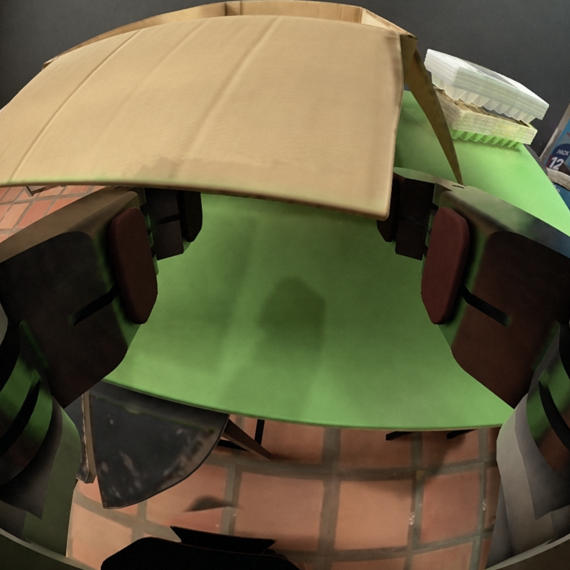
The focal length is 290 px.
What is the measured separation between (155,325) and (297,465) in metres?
0.72

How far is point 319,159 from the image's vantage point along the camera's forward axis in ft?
0.27

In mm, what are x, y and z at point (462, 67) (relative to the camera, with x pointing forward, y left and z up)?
(282, -257, 320)

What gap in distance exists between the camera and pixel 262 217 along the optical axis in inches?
10.27

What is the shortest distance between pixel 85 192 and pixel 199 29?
171.4 cm

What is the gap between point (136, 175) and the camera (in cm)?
8.1

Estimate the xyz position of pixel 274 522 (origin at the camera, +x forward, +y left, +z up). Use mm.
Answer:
(619, 32, -665)

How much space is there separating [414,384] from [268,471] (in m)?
0.71

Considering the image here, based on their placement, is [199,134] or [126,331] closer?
[126,331]

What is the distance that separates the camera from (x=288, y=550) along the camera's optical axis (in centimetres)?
57.0

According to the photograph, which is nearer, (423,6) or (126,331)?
(126,331)

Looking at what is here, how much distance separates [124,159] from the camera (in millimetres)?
84

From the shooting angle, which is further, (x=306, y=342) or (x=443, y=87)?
(x=443, y=87)

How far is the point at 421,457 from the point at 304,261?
0.84m

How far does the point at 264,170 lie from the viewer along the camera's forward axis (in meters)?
0.08

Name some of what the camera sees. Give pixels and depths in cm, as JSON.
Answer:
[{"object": "open cardboard box", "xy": [291, 90], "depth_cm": 9.3}]

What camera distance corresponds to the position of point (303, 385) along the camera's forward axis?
181mm

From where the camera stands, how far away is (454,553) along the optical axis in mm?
516
